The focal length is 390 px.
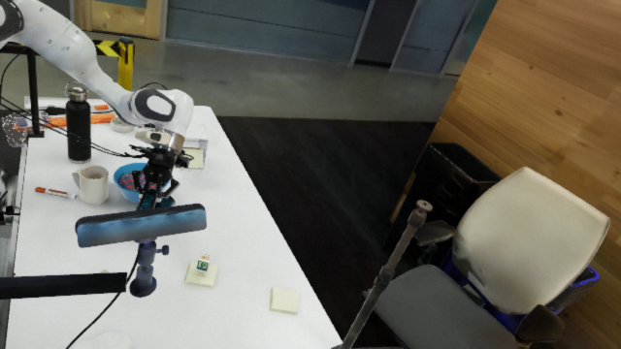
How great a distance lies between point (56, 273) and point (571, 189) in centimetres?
213.5

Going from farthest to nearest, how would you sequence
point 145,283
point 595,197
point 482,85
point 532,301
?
point 482,85 > point 595,197 > point 532,301 > point 145,283

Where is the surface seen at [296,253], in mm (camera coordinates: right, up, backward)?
(-88, -496, -2444)

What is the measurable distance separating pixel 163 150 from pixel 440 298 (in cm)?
130.4

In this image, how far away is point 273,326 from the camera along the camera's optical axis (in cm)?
106.3

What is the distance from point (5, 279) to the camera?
521mm

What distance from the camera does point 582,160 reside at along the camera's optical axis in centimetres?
185.4

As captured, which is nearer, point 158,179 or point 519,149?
point 158,179

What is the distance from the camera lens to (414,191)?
2294 mm

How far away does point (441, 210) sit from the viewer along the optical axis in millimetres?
2133

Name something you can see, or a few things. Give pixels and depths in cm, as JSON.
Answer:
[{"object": "chair", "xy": [519, 222], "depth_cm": 165.8}, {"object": "off-white mug", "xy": [87, 179], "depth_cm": 118.8}]

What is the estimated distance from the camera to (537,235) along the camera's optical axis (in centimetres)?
161.7

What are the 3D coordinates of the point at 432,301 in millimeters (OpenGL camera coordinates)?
(522, -547, -1669)

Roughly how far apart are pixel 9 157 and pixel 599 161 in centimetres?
327.6

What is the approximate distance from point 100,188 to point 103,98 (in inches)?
11.51

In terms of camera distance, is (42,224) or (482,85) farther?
(482,85)

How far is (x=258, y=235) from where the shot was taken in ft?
4.410

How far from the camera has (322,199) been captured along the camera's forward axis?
3.019m
